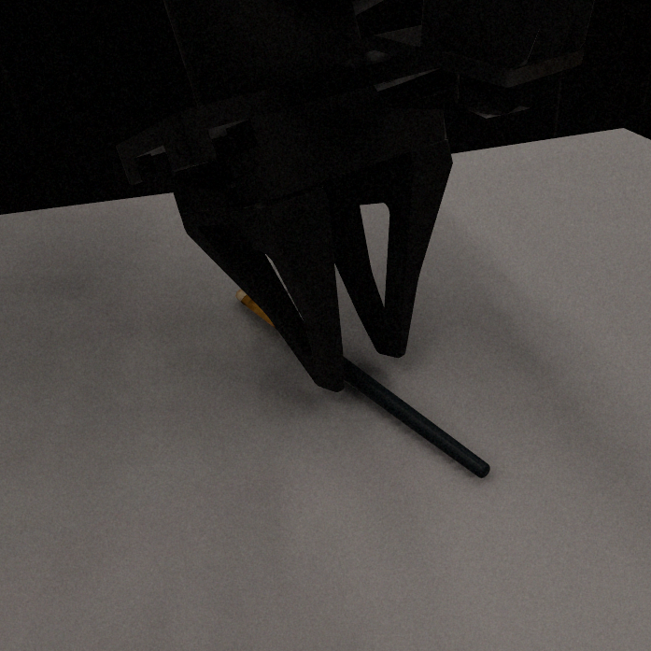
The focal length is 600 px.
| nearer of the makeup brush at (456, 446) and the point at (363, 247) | The makeup brush at (456, 446) |
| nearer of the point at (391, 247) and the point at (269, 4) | The point at (269, 4) |
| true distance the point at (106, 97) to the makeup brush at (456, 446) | 1.294 m |
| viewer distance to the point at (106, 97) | 1.261 m |
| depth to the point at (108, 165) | 1.325 m |
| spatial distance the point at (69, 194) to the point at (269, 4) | 1.355 m |
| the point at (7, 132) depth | 1.297 m |
